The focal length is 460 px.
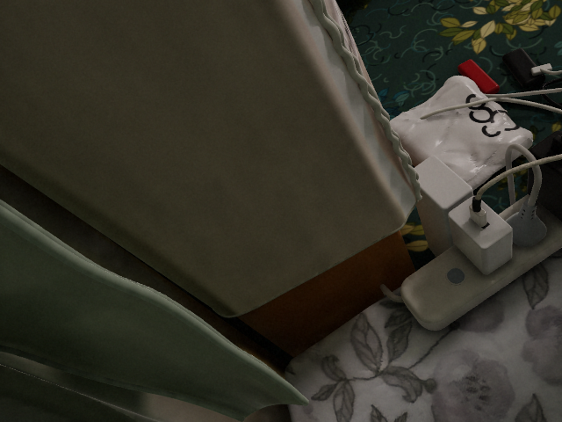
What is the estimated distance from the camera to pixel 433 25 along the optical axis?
71.3cm

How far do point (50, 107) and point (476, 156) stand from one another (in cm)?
47.1

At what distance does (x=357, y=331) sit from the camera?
44.7cm

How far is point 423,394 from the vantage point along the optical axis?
15.64 inches

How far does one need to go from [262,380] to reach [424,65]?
1.936 ft

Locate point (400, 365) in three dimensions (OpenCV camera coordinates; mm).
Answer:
(108, 139, 417)

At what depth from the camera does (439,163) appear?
415 mm

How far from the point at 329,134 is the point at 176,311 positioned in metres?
0.157

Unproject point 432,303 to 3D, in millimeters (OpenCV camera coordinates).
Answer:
(133, 81, 405)

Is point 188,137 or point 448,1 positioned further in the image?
point 448,1

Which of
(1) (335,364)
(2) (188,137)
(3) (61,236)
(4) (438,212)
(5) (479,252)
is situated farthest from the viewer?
(1) (335,364)

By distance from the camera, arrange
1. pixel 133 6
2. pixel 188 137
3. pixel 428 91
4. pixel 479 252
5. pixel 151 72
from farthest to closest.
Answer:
pixel 428 91 → pixel 479 252 → pixel 188 137 → pixel 151 72 → pixel 133 6

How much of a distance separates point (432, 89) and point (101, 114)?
54.5 cm

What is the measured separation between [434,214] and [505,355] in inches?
5.23

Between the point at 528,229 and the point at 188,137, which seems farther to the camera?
the point at 528,229

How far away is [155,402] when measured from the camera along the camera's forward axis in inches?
11.44

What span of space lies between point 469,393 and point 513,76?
424 mm

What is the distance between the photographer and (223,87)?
227 mm

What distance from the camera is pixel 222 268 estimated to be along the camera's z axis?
0.325m

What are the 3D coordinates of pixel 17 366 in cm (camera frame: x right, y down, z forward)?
(-11.2, 6.6, 19.6)

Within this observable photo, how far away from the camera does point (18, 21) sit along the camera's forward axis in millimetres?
172

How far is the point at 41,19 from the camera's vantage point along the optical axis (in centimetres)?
17.5

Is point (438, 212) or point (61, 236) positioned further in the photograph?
point (438, 212)
